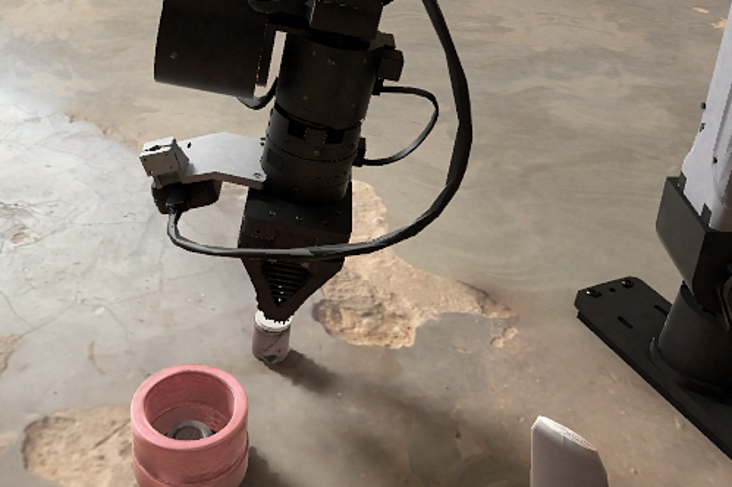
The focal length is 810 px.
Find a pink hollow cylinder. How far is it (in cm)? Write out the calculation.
Pixel: (220, 456)
Edges: (189, 363), (189, 483)
Span in the image = 483 - 363 = 120 px
Physical span ≈ 7.4 cm
Depth = focal length × physical span / span in the image = 810 × 7.4 / 120 = 50.0 cm
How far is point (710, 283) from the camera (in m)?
0.521
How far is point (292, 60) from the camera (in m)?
0.460
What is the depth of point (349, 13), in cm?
42.2
